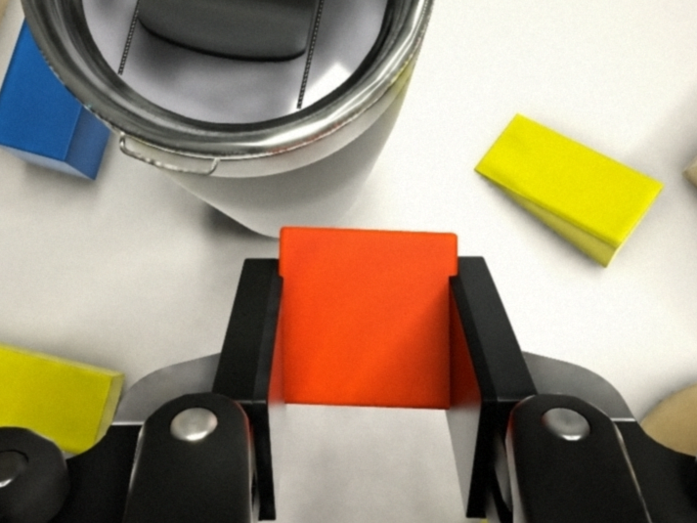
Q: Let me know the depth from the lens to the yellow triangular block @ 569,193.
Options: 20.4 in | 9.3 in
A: 9.3 in
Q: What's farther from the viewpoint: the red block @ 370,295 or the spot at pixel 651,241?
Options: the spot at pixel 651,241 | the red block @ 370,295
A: the spot at pixel 651,241
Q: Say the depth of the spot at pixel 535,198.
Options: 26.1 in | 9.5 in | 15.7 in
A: 9.5 in
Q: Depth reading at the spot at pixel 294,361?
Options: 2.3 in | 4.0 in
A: 4.0 in
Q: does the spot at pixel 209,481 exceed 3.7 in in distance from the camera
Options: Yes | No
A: No
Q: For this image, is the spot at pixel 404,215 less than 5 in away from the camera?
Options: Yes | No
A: No
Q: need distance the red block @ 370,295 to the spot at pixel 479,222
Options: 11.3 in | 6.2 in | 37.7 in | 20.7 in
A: 6.2 in
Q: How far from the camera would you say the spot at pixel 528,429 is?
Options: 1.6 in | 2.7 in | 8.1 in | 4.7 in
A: 2.7 in
